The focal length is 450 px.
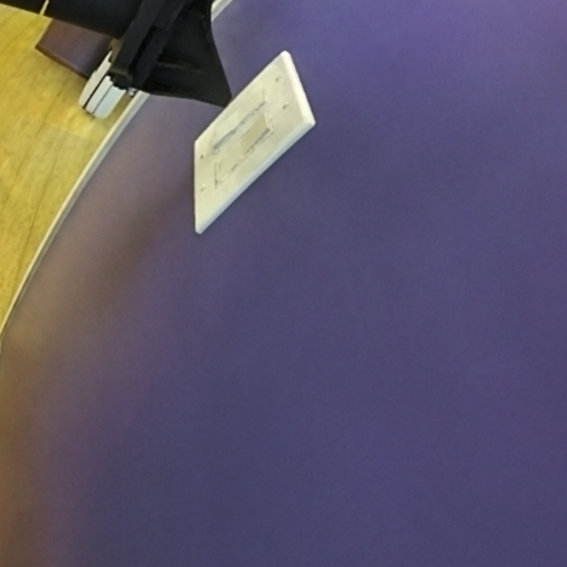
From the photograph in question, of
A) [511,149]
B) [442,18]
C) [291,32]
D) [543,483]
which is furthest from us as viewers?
[291,32]

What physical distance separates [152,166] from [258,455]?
1.314 feet

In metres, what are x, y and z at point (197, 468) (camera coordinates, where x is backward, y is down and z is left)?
(-0.248, 0.107, 0.053)

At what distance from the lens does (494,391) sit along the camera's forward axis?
0.458 ft

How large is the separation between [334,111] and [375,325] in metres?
0.154

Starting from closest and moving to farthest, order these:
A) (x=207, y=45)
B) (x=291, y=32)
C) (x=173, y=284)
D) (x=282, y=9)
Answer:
1. (x=207, y=45)
2. (x=173, y=284)
3. (x=291, y=32)
4. (x=282, y=9)

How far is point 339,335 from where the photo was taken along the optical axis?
0.203 metres

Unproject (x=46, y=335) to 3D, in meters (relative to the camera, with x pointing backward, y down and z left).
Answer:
(-0.654, 0.079, 0.379)

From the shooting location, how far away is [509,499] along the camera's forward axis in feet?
0.398

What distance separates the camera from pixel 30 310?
0.853 m

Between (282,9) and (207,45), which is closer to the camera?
(207,45)

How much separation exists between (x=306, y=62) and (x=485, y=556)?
343 mm

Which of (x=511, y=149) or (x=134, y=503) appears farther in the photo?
(x=134, y=503)

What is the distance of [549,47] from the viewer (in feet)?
0.548

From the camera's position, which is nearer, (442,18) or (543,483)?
(543,483)

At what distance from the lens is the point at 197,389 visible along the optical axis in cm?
27.4

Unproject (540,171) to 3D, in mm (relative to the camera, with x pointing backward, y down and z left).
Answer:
(-153, -45, -99)

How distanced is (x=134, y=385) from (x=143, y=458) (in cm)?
6.6

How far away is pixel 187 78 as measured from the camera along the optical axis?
298 millimetres

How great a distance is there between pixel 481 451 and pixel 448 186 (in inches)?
4.42

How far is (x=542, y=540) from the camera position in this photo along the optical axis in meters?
0.108

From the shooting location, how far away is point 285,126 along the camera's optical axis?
0.300 m

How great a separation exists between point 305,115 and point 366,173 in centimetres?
8.4
